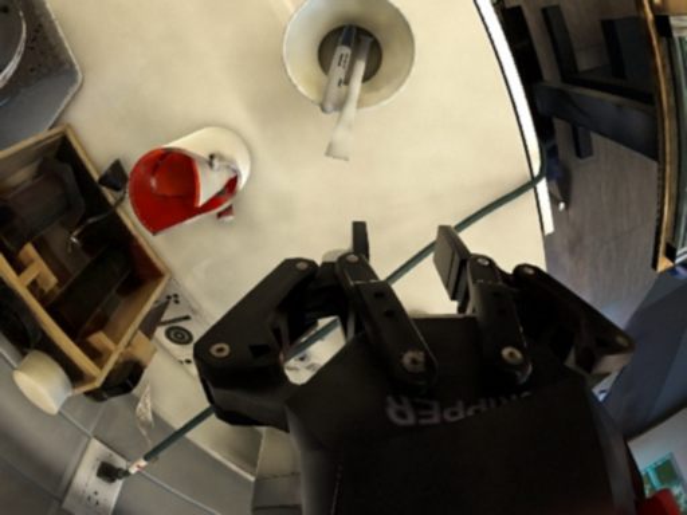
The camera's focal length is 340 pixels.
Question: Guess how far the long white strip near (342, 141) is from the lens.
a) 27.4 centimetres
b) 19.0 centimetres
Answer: b) 19.0 centimetres

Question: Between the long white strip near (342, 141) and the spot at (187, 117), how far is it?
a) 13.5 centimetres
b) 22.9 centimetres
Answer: b) 22.9 centimetres

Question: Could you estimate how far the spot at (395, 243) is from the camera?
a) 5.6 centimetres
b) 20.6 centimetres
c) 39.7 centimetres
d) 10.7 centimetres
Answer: c) 39.7 centimetres

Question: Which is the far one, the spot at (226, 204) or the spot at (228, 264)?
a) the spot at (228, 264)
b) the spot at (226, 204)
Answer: a) the spot at (228, 264)

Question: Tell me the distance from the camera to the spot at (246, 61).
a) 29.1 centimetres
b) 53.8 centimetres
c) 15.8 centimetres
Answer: a) 29.1 centimetres

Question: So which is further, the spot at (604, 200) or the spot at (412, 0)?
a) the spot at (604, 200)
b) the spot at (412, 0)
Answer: a) the spot at (604, 200)

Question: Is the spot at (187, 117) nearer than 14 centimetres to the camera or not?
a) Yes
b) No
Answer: b) No

